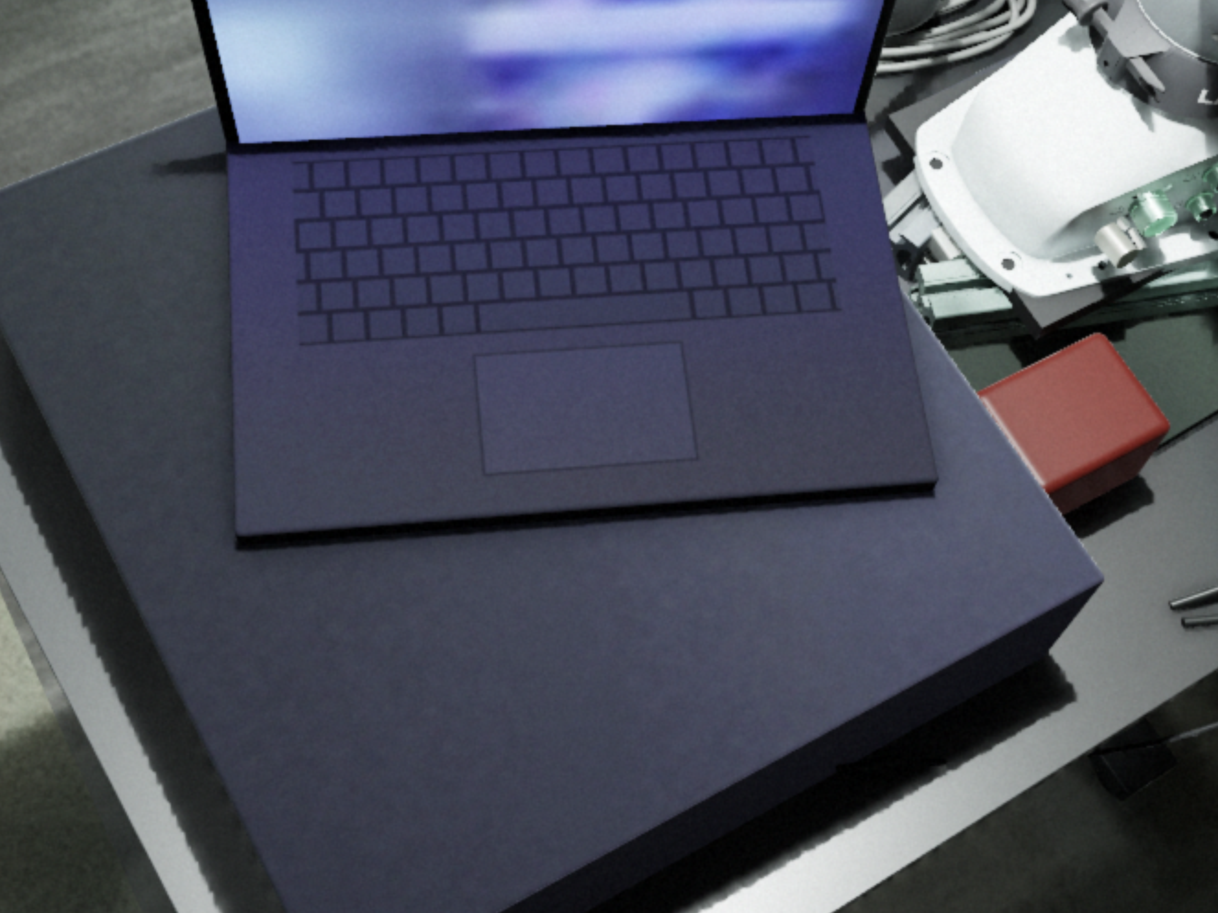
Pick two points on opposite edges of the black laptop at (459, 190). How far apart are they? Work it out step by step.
Physical span ≈ 35.4 cm
Edges: (228, 197), (877, 178)
Span in the image = sqrt((877 - 228)^2 + (197 - 178)^2) = 649 px
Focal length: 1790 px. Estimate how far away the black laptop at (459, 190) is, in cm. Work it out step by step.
Depth = focal length * physical span / span in the image = 1790 * 35.4 / 649 = 97.6 cm
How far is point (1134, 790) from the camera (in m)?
1.858
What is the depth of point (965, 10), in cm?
122.7
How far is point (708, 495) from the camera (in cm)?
90.7
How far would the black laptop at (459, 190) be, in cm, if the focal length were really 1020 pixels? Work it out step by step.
Depth = focal length * physical span / span in the image = 1020 * 35.4 / 649 = 55.6 cm
